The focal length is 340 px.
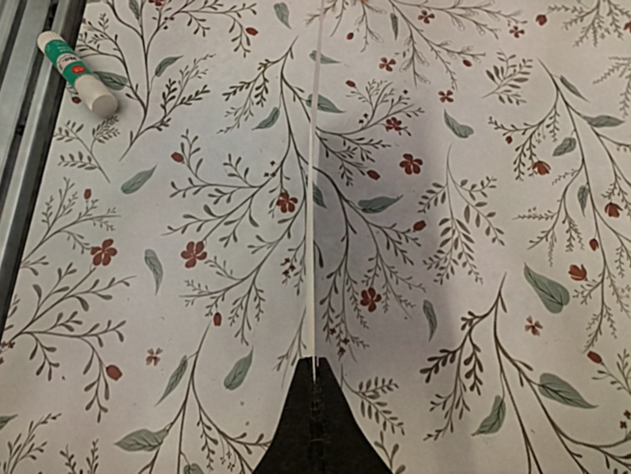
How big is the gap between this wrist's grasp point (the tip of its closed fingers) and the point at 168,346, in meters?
0.151

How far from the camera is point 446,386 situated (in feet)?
0.692

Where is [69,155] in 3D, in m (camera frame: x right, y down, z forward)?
(-0.190, -0.062, 0.255)

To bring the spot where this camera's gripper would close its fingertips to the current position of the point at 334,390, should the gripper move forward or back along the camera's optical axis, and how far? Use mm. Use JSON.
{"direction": "back", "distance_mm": 19}

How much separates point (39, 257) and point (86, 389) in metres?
0.098

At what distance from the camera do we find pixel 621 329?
22.4 centimetres

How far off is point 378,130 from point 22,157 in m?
0.274

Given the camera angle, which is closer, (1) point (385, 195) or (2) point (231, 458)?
(2) point (231, 458)

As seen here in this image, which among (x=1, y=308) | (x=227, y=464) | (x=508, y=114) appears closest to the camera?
(x=227, y=464)

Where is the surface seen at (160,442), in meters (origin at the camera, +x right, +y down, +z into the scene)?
(-0.091, 0.121, 0.198)

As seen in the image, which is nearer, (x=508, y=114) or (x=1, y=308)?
(x=1, y=308)

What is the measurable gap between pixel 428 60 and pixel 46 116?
0.318 metres

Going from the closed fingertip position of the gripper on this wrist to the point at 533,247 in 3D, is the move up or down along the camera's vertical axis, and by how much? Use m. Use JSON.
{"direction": "up", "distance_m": 0.033}

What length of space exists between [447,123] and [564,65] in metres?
0.113

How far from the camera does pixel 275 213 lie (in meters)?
0.243

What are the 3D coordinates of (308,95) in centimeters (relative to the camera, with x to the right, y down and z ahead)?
(-0.6, -11.3, 27.5)

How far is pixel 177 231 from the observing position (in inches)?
9.37

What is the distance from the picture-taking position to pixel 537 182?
25.4 cm

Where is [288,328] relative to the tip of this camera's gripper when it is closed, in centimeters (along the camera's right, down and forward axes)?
(-1.7, 1.9, 12.0)

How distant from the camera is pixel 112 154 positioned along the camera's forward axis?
25.6 centimetres

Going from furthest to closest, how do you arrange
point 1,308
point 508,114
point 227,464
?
point 508,114 → point 1,308 → point 227,464

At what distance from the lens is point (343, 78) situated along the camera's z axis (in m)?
0.281

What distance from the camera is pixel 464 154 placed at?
26.0 cm

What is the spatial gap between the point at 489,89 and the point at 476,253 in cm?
13.7

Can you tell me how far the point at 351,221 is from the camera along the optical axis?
0.796ft

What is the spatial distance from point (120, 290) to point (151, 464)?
0.107m

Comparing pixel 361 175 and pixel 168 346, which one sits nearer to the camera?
pixel 168 346
